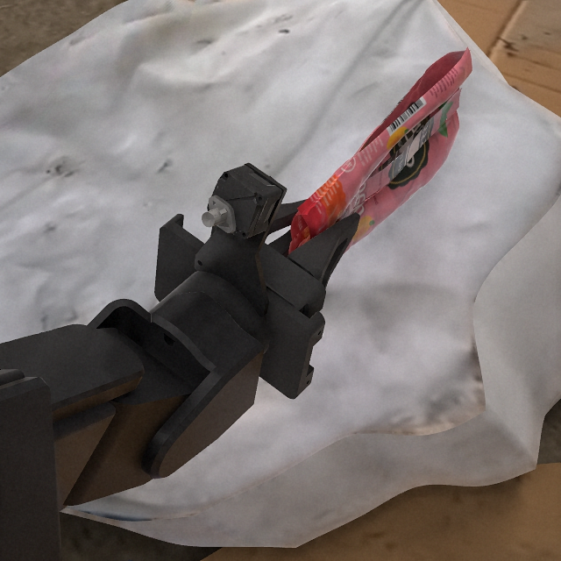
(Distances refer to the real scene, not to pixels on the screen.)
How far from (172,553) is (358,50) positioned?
37.4cm

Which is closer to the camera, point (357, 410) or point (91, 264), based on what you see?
point (357, 410)

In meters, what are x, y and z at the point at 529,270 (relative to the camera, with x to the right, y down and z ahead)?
(0.154, -0.006, 0.898)

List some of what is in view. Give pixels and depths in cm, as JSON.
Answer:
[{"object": "pink printed wrapper", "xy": [354, 183], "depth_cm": 79.2}]

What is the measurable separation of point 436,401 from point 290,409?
86 millimetres

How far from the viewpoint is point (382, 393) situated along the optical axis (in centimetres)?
84.9

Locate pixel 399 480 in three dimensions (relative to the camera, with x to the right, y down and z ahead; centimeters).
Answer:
(7.2, 12.2, 88.0)

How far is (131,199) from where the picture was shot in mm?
1016

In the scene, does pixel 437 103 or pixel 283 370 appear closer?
pixel 283 370

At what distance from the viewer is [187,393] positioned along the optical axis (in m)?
0.70

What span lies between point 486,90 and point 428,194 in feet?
0.29

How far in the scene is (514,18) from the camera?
4.311 ft

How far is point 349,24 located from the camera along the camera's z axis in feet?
3.38

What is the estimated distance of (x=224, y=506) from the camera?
0.80 m

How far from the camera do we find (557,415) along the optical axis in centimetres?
98.5

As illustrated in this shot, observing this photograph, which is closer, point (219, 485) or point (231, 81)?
point (219, 485)

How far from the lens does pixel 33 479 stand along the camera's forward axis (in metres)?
0.51

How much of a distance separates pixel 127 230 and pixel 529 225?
0.28m
